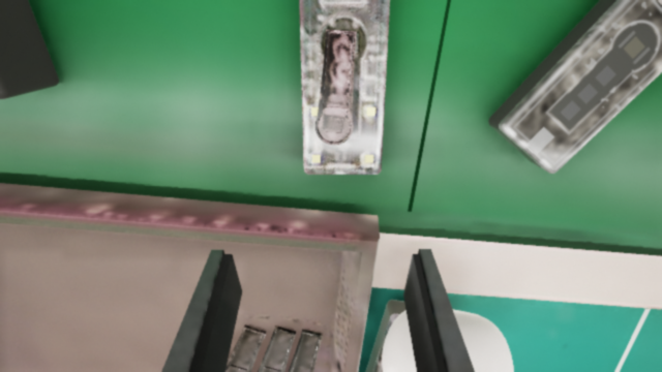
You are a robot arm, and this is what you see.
Q1. Check whether point (606, 248) lies at a greater depth than the electronic gadget at pixel (365, 98).
A1. yes

Q2. Distance from point (606, 248) to the electronic gadget at pixel (365, 98) in inches?
A2. 7.8 inches

Q3. how far past point (487, 329) is point (86, 125), depth-wise
Measure in inches.
A3. 1.5 inches

Q4. From this vantage point, how far off is point (520, 99) in inches?
A4. 7.6 inches

